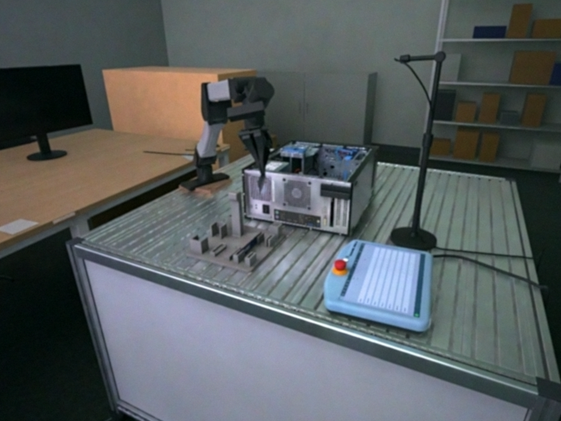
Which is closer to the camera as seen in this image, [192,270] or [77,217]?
[192,270]

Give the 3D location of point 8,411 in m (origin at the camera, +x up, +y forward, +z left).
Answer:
(-0.798, 1.517, 1.081)

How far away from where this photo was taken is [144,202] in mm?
2179

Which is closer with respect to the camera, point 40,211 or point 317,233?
point 317,233

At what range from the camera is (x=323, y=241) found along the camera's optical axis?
110.6cm

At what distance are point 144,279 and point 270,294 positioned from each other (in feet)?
1.20

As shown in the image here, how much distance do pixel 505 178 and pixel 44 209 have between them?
1.89 m

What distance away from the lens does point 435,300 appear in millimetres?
863

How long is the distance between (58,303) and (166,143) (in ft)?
3.68

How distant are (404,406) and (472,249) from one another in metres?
0.49

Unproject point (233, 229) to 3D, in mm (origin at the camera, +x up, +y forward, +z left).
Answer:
(-58, 1123, 141)

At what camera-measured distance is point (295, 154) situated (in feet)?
4.52

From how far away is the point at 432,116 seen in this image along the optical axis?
94.5 centimetres

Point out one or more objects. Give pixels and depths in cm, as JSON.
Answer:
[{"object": "monitor", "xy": [53, 90], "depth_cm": 206.9}, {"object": "parts holder plate", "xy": [221, 248], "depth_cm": 104.6}, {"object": "paper", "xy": [17, 227], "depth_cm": 131.8}, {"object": "teach pendant", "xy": [396, 298], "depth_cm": 78.9}]

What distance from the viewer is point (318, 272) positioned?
37.69 inches

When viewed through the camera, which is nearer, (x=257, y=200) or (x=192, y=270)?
(x=192, y=270)

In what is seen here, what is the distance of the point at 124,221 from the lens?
4.074 feet

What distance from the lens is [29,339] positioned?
1875 mm
